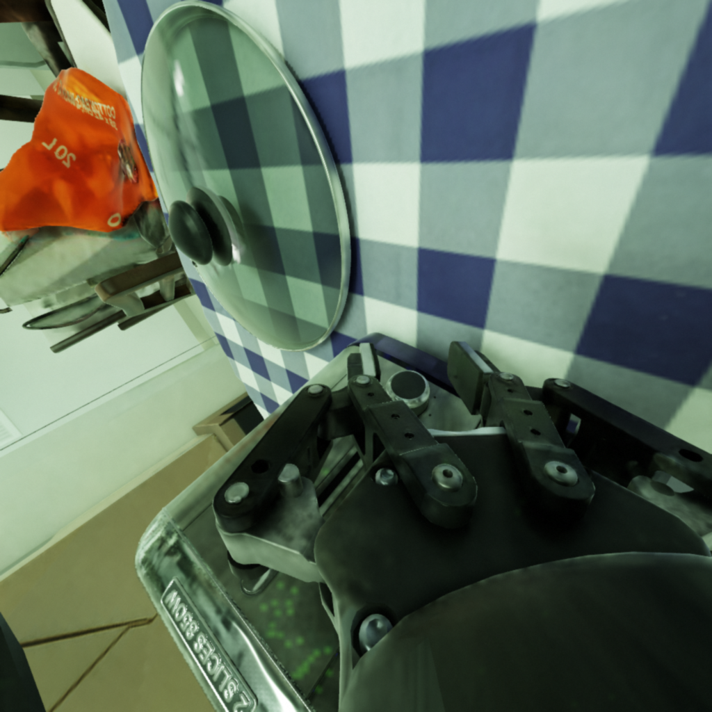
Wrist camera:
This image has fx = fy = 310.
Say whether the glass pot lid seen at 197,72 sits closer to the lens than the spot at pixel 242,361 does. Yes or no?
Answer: yes
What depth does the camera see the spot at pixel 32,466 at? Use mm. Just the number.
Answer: 744
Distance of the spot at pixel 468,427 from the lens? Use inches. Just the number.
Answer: 6.5
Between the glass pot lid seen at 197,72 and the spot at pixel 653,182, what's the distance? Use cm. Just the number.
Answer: 24.0
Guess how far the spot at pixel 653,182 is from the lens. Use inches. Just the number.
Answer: 4.2
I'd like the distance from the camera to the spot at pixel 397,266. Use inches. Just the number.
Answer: 7.5
